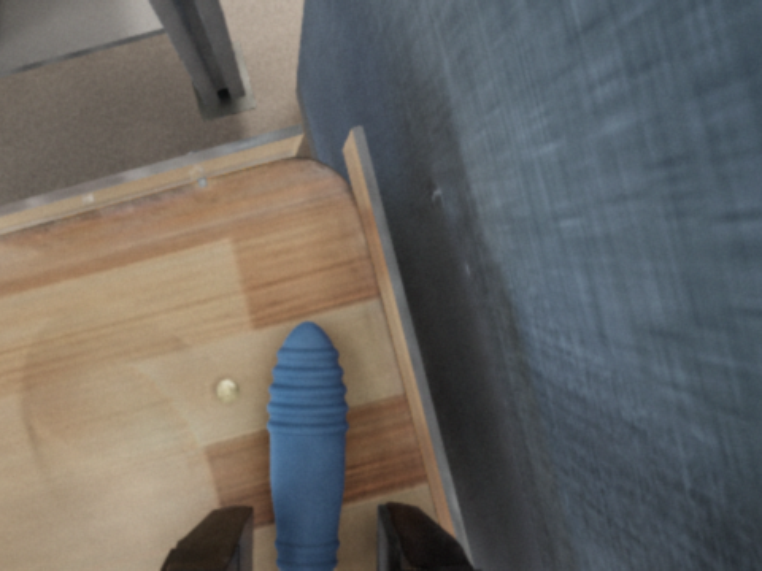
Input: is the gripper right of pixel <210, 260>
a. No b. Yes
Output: b.
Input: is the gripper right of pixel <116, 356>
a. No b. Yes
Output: b.
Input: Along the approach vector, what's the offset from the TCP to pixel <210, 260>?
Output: 14 millimetres.
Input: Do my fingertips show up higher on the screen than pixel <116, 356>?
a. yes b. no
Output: b.
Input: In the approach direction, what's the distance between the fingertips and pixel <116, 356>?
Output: 14 millimetres.
